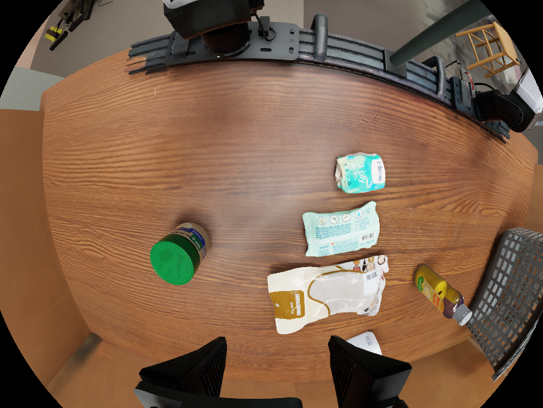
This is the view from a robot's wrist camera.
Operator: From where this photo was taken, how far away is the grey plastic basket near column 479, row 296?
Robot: 330 mm.
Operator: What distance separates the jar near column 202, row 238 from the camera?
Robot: 283 mm.
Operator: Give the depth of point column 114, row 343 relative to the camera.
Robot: 410 mm.
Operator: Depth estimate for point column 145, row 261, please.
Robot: 327 mm.
